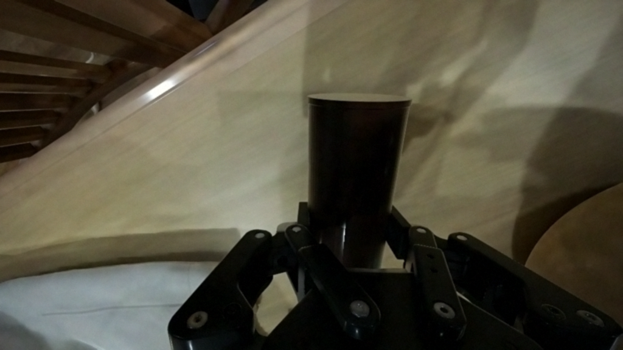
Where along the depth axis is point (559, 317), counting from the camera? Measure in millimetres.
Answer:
71 millimetres.
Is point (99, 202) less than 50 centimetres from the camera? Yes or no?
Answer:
Yes.
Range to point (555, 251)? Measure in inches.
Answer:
6.7 inches.
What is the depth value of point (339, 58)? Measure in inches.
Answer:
6.3 inches.
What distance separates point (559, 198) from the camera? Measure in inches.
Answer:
8.4 inches.
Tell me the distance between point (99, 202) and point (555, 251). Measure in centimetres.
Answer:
38.0 centimetres.
